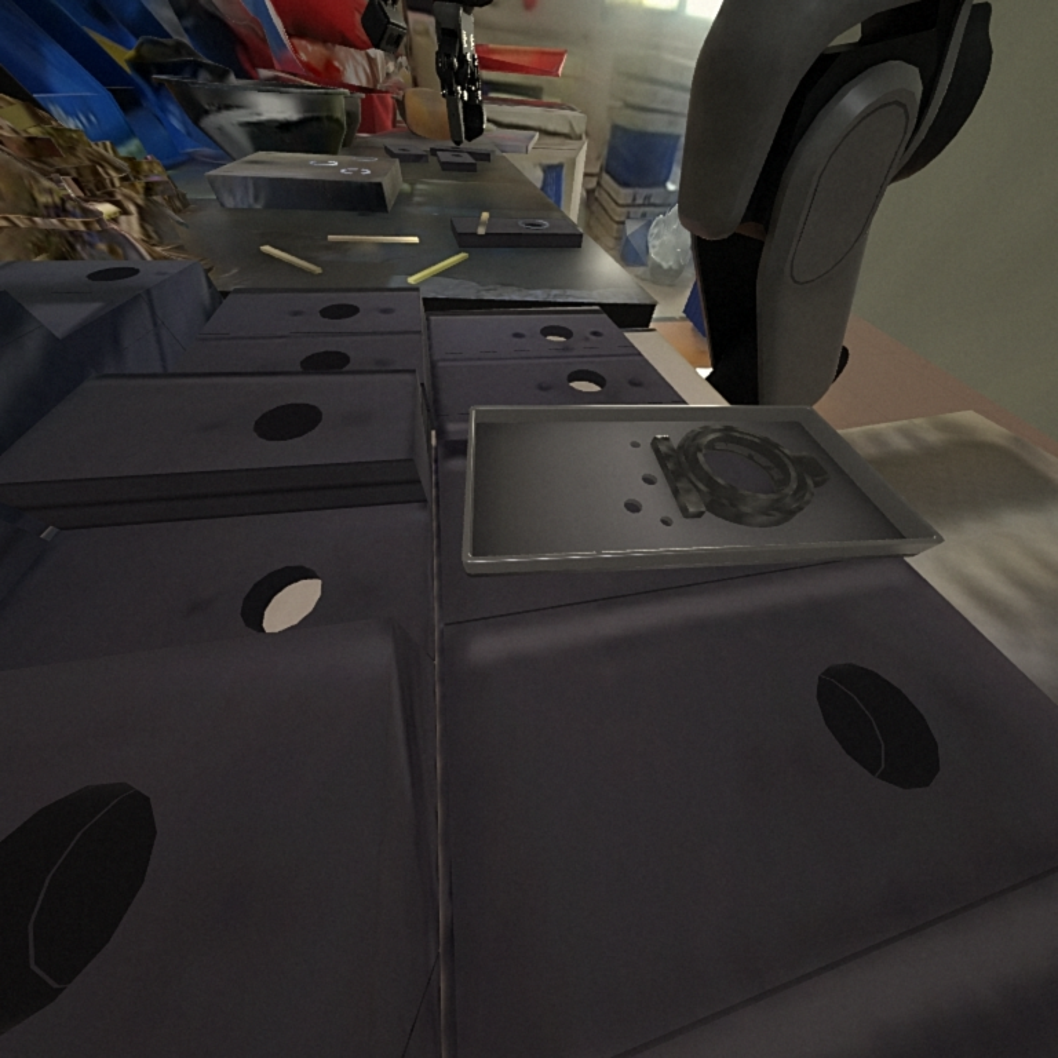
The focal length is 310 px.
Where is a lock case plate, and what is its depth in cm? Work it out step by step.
Position in the image: (525, 510)
Edge pixels: (465, 491), (896, 491)
Apparent size = 896 - 465 = 431 px
True size: about 11.1 cm
Depth = focal length * true size / apparent size = 310 * 11.1 / 431 = 8.0 cm
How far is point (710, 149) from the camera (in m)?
0.392
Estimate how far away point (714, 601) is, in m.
0.066
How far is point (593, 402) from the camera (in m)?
0.135
